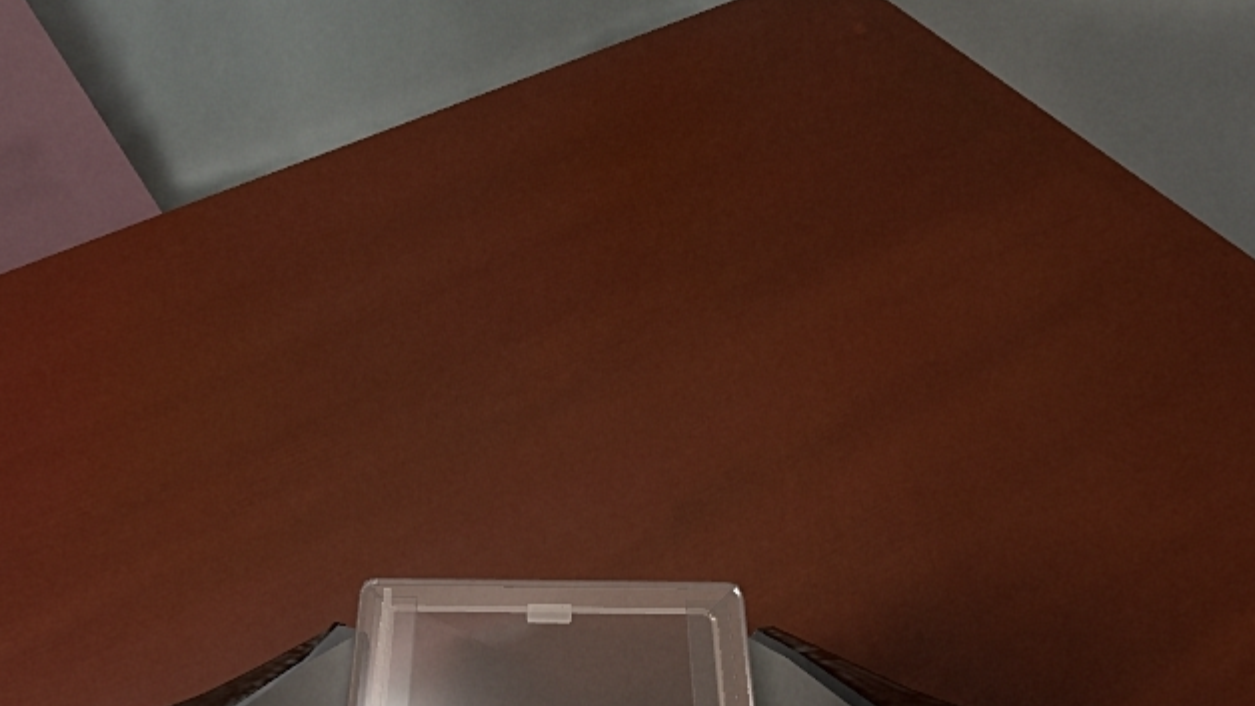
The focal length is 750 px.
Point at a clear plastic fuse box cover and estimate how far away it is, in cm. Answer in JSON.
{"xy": [438, 665], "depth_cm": 11.5}
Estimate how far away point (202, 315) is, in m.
0.22
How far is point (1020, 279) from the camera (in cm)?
21.9
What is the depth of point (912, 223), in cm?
23.1
